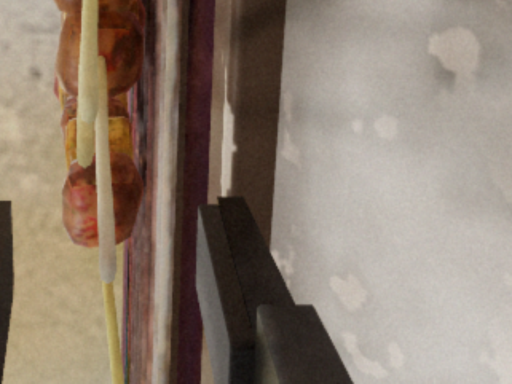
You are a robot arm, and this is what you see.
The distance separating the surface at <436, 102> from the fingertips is 2.3 inches.
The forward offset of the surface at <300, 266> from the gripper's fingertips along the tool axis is 1.6 inches.
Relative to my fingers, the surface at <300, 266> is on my right.
